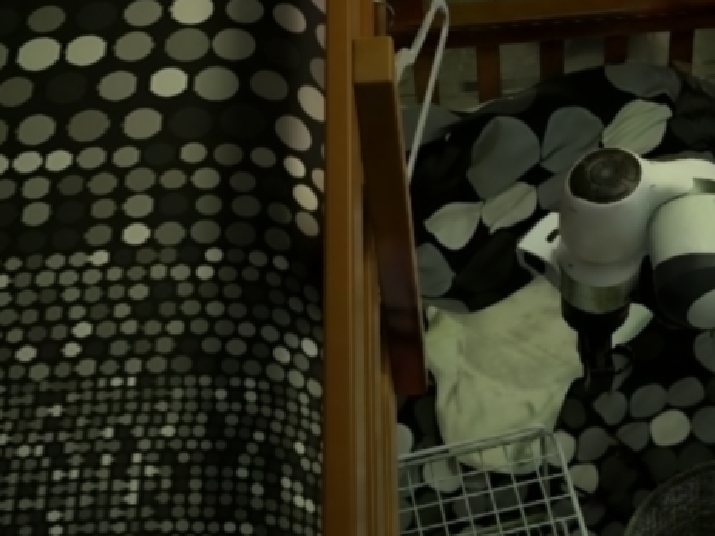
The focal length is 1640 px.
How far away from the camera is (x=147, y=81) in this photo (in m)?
1.367

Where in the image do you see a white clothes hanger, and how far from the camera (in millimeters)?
(406, 57), 1759 millimeters

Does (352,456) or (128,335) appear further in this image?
(128,335)

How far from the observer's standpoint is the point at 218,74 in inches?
53.94

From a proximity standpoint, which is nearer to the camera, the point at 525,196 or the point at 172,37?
the point at 172,37

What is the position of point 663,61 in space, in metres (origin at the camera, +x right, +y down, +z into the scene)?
(0.688, -0.466, 3.689)

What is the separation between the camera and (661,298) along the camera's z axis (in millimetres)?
1594

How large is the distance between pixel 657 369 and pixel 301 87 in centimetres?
99.0

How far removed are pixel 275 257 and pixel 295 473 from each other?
7.39 inches

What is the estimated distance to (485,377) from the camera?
2.200m

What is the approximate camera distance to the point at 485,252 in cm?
239.9

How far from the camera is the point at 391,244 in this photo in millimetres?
1282

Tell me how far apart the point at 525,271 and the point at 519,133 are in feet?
0.695

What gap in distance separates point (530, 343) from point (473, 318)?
0.315ft

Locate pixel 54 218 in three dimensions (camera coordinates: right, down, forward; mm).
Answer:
(-233, -38, 1279)

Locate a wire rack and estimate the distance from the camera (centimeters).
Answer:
(476, 441), 174.8 centimeters

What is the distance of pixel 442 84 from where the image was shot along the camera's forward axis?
145.99 inches

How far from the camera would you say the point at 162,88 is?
1.360 metres

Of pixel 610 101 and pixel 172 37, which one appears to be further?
pixel 610 101
